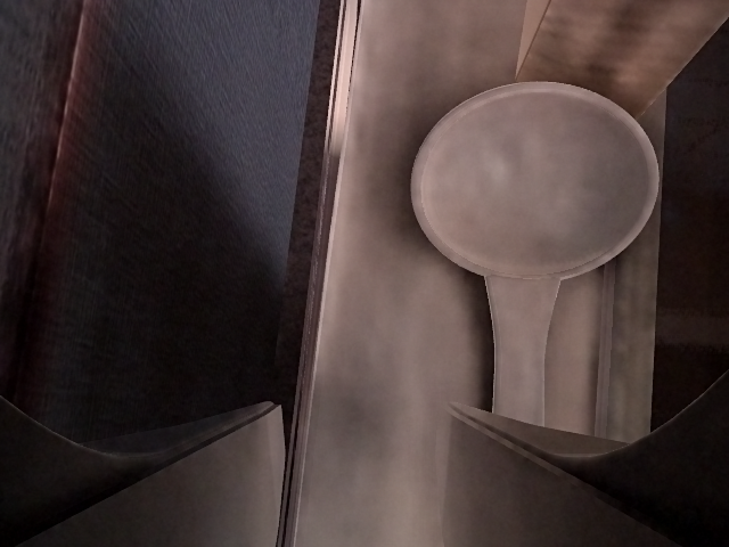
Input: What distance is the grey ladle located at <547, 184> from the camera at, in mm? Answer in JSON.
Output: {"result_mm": 144}
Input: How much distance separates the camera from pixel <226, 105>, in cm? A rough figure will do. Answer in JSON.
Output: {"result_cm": 43}
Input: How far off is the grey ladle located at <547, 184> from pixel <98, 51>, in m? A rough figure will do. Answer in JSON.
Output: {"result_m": 0.16}
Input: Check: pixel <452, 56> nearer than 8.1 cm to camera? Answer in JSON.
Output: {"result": false}
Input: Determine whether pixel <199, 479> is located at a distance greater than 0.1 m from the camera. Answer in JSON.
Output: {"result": false}
